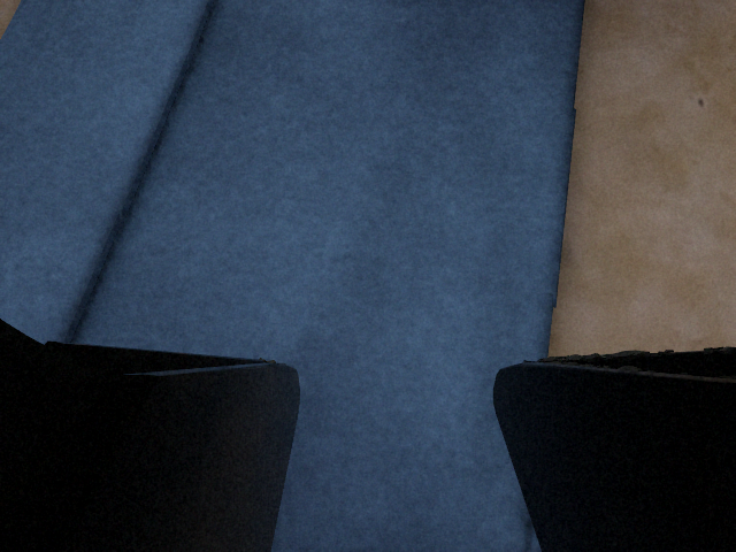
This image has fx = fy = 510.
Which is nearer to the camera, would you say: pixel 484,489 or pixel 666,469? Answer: pixel 666,469
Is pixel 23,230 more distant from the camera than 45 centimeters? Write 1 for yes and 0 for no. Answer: 0
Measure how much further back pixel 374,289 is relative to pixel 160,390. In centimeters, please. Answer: 14
